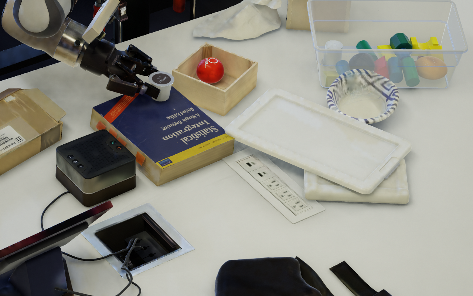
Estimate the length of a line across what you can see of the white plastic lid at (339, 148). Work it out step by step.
Physical size: about 33.9 cm
Edge pixels: (244, 110), (393, 170)
Apparent size = sqrt((393 - 244)^2 + (170 - 110)^2) = 161 px
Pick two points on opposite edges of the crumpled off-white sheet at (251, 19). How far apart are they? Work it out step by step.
Physical size: about 17.0 cm
Edge pixels: (205, 19), (280, 19)
Apparent size = 280 - 205 = 75 px
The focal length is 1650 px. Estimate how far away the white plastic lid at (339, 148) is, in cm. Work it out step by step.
Depth = focal length * physical size / apparent size = 1650 * 33.9 / 161 = 347.4 cm
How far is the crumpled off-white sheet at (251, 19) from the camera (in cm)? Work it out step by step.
Depth = focal length * physical size / apparent size = 1650 * 17.0 / 75 = 374.0 cm
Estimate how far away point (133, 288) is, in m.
2.997
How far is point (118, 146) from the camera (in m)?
3.210
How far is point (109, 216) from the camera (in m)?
3.152
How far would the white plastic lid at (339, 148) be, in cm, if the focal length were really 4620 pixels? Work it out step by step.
Depth = focal length * physical size / apparent size = 4620 * 33.9 / 161 = 972.8 cm
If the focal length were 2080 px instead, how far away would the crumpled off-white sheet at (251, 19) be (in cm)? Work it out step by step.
Depth = focal length * physical size / apparent size = 2080 * 17.0 / 75 = 471.5 cm
